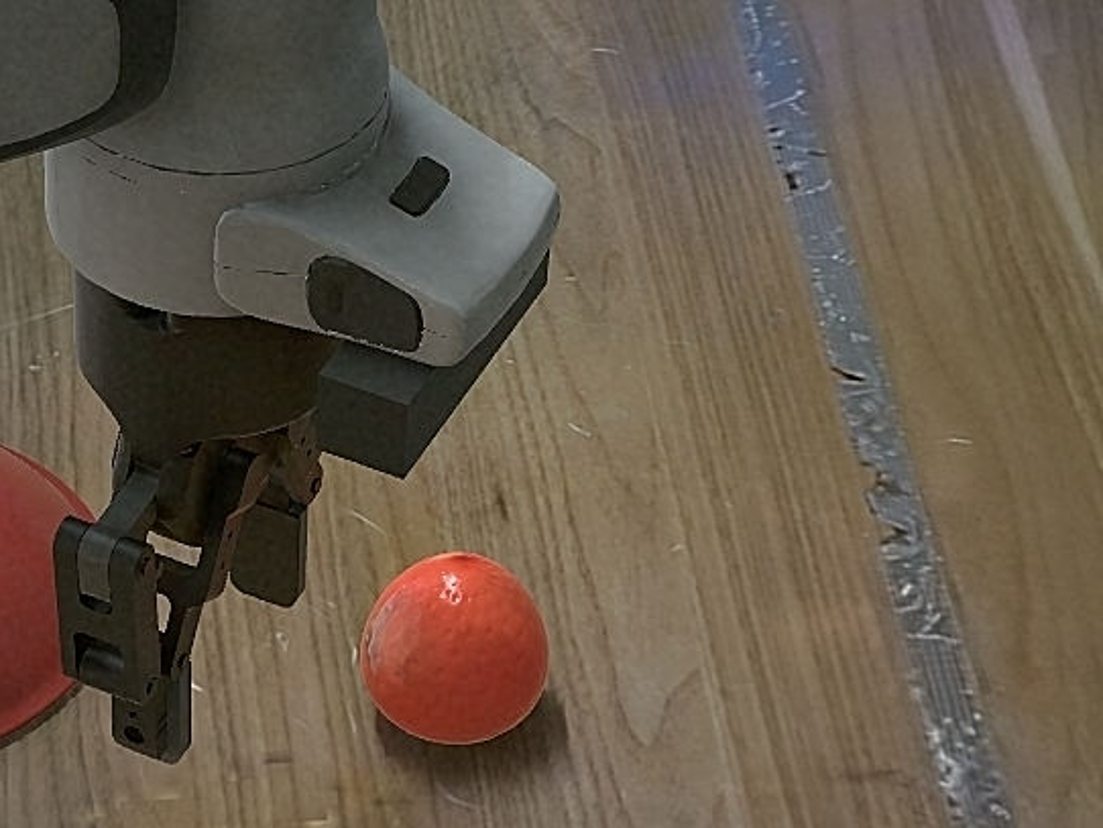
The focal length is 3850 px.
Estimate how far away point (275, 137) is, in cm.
94.5
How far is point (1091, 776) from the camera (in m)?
1.238
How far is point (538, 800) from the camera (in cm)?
121.4
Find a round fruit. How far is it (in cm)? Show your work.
Pixel: (436, 627)
Edges: (411, 566), (495, 736)
Size in the image = √((495 - 411)² + (736 - 566)²) = 190 px
Real size ≈ 6.0 cm
Distance from the camera = focal length × real size / size in the image = 3850 × 6.0 / 190 = 121.6 cm
